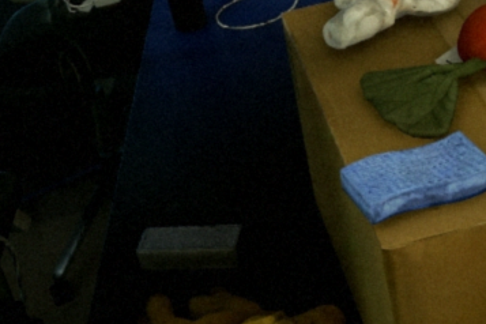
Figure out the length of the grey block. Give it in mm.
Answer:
131 mm
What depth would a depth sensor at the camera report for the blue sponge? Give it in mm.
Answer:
811 mm
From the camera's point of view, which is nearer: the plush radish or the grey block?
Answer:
The plush radish
